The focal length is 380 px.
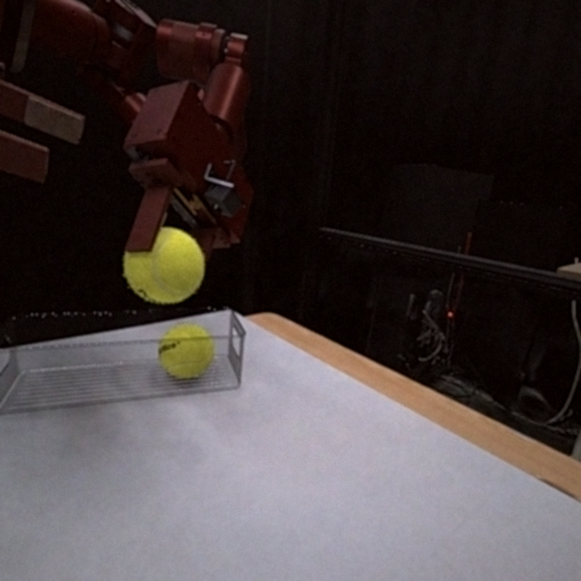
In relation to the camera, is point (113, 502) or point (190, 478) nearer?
point (113, 502)

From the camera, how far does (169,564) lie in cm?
25.1

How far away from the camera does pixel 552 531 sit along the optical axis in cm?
30.0

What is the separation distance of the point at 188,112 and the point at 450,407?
46.1 centimetres

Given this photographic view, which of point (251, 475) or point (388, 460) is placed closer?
point (251, 475)

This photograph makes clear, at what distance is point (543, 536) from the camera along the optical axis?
0.29 m

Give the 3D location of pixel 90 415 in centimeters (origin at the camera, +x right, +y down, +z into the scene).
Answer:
(-20.6, 12.9, 39.4)

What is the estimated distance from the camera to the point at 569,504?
0.33m

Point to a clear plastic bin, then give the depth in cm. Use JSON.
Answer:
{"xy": [53, 379], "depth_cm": 38.2}

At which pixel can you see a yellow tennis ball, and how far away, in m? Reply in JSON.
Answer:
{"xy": [183, 276], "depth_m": 0.311}

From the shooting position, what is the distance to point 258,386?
47.5cm

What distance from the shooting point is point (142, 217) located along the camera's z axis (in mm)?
315

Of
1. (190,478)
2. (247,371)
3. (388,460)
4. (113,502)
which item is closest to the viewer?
(113,502)

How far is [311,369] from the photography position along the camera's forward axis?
1.728 feet

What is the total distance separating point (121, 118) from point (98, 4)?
0.596ft

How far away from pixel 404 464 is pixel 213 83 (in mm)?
433

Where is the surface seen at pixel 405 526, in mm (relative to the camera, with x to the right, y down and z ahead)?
(88, 181, 294)

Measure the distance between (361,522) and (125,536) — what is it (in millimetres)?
172

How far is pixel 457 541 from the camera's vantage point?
285mm
